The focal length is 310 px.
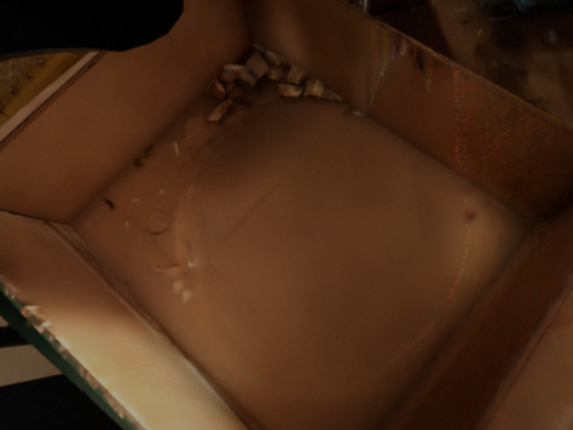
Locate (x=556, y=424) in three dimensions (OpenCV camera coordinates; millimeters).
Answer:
(100, 78, 101)

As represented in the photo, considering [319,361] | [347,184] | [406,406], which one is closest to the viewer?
[406,406]

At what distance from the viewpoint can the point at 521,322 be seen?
0.122 metres

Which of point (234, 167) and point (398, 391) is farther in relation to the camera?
point (234, 167)

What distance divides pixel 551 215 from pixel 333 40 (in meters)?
0.174

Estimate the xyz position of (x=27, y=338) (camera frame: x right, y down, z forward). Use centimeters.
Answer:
(-17.5, 8.5, 21.9)

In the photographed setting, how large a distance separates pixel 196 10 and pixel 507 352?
0.847 ft

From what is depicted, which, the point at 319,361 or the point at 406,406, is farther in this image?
the point at 319,361

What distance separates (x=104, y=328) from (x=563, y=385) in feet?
0.688

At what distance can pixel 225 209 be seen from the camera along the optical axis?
0.740 feet

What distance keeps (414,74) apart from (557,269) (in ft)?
0.408

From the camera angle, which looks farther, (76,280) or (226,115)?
(226,115)

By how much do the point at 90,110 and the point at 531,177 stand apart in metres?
0.262

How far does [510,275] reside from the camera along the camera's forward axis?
0.166 m

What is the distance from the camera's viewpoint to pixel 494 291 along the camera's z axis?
0.557 feet

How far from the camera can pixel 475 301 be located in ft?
0.594

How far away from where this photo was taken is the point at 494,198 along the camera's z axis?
0.657ft

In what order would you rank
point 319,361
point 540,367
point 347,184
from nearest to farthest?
point 540,367, point 319,361, point 347,184

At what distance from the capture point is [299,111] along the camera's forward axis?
0.801 feet

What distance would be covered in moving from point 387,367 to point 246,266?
11.0cm

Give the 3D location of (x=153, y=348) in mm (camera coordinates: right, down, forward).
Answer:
(-77, 78, 181)

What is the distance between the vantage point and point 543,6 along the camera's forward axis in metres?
0.317

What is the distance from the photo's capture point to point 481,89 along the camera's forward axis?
15.3cm
